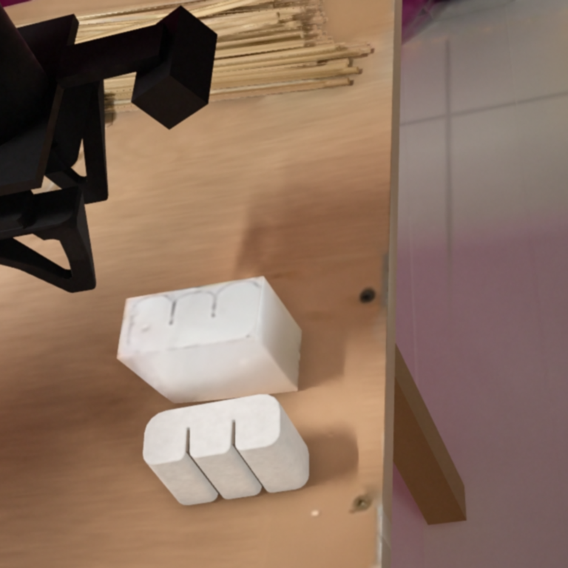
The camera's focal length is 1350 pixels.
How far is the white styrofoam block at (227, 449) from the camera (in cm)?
64.9
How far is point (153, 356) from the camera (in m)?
0.675
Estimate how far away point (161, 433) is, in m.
0.652
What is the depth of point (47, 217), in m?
0.587
